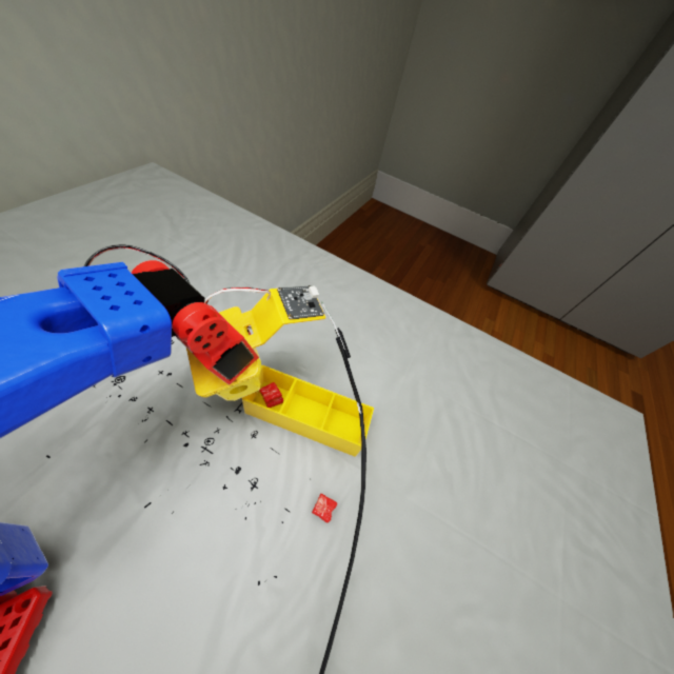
depth at point (x=606, y=469): 0.390 metres
point (x=444, y=364) z distance from camera: 0.450 metres
point (x=211, y=13) → point (x=177, y=329) length: 0.930 metres
